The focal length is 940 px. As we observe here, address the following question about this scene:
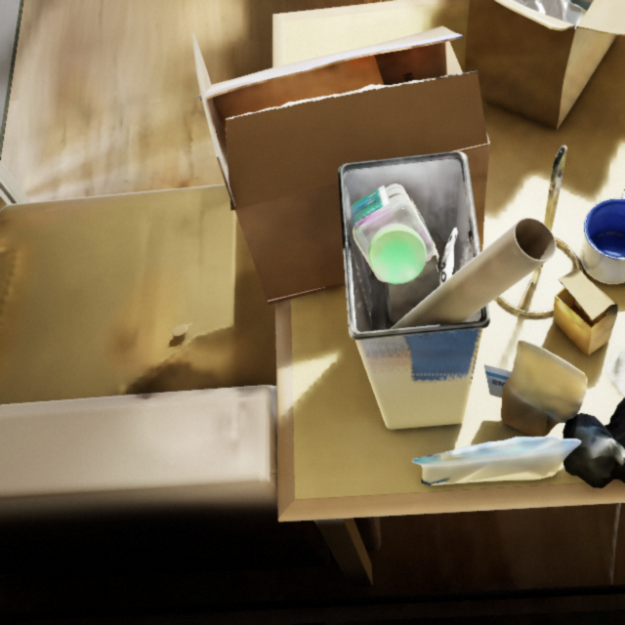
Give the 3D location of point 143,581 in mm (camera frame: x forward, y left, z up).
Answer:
(2036, 368, -585)

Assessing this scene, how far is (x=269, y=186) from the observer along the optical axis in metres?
1.159

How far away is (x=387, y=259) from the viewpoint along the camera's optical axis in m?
0.963

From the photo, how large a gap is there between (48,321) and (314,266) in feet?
2.276

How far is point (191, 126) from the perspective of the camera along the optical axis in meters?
2.557

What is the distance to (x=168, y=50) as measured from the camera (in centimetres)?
268.6

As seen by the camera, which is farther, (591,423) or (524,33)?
(524,33)

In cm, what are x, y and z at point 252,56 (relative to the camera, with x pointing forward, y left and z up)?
(263.7, 16.9, 72.2)

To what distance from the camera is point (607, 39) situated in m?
1.483

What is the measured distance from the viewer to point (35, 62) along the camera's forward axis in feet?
8.958

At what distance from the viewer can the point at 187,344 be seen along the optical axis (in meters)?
1.746

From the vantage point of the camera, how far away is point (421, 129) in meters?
1.145

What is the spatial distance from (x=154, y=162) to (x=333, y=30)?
1.010 metres

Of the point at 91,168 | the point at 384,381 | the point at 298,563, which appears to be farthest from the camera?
the point at 91,168

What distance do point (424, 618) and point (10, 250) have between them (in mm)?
1134

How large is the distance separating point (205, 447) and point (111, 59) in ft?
5.830

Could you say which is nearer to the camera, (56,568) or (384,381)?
(384,381)
